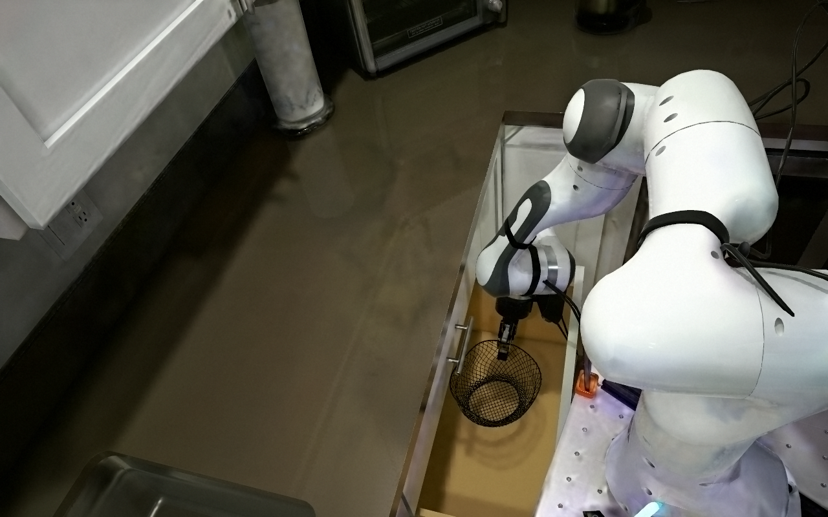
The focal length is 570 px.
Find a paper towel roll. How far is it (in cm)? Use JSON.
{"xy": [288, 57], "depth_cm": 125.8}
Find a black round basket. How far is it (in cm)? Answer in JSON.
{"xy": [502, 423], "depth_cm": 111.5}
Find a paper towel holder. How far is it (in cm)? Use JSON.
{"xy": [302, 130], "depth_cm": 136.7}
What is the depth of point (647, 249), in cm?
50.2
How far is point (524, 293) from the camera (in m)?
1.039
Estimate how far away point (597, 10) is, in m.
1.458
